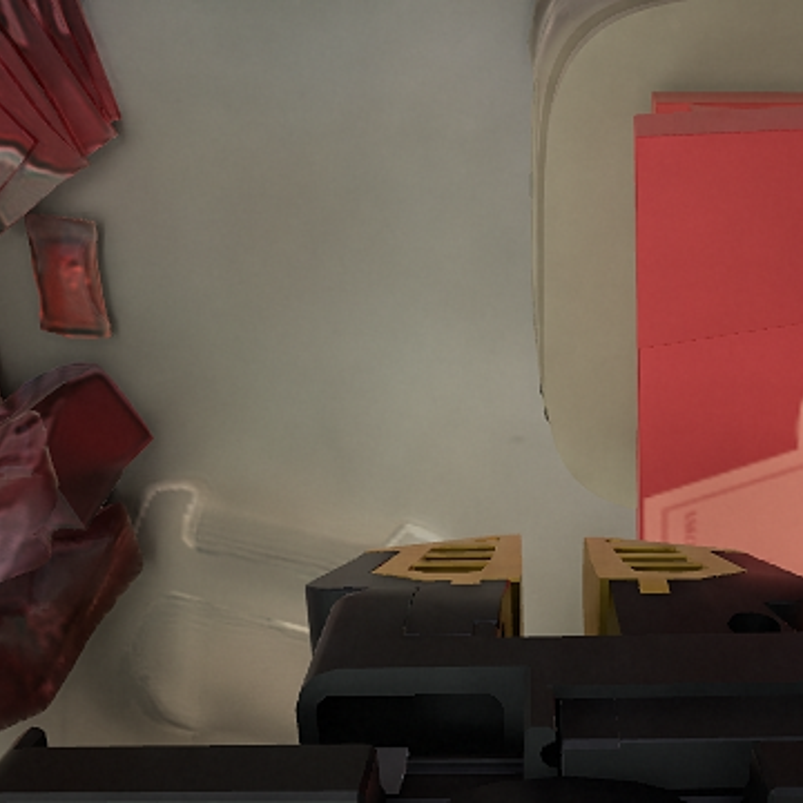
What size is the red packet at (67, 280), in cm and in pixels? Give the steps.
Real size ≈ 9.9 cm
Edges: (58, 216), (76, 338)
Size in pixels = √((76 − 58)² + (338 − 216)²) = 123 px
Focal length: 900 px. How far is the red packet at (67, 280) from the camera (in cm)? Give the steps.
Depth = focal length × real size ÷ size in pixels = 900 × 9.9 ÷ 123 = 72.4 cm
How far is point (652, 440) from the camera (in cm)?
23.0
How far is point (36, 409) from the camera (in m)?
0.687
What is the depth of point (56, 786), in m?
0.075
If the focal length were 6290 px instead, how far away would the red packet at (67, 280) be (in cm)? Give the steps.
Depth = focal length × real size ÷ size in pixels = 6290 × 9.9 ÷ 123 = 506.3 cm
